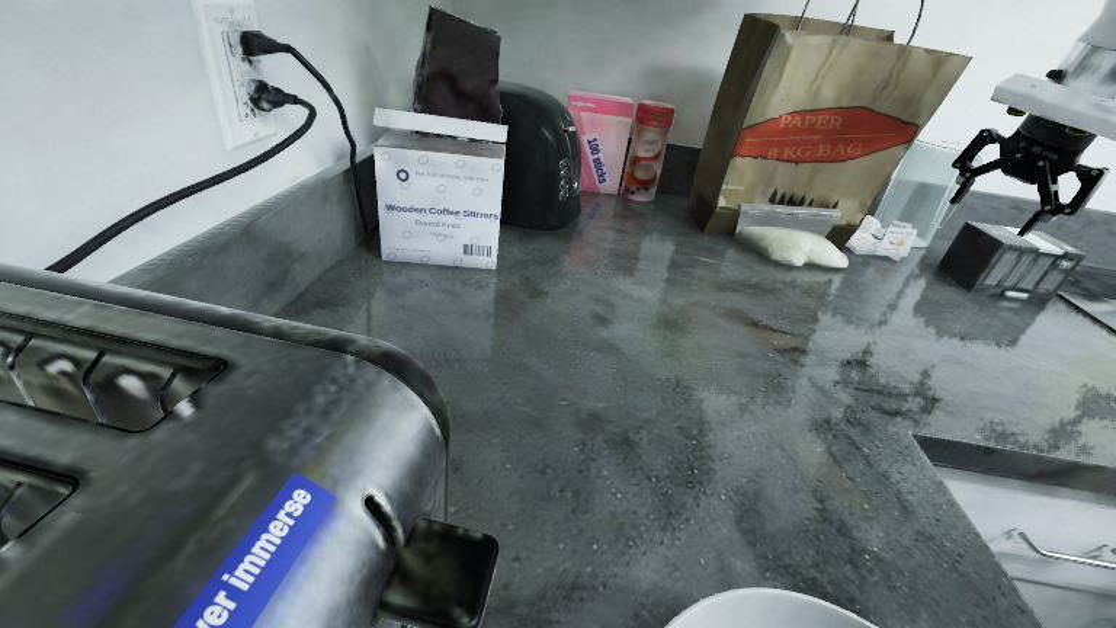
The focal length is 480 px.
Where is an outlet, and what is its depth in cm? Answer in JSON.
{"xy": [224, 85], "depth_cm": 39.9}
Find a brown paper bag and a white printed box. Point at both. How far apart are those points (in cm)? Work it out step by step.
Brown paper bag: at (844, 83), depth ≈ 67.8 cm
White printed box: at (419, 189), depth ≈ 56.1 cm
Difference across the image ≈ 59.1 cm
Depth difference = 67.8 − 56.1 = 11.7 cm
Straight-line distance = √(difference across the image² + depth difference²) = √(59.1² + 11.7²) = 60.2 cm
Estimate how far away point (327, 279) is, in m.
0.552
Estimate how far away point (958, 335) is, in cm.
63.9
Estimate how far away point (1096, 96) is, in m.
0.526
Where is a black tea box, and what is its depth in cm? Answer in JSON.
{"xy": [1009, 263], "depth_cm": 73.4}
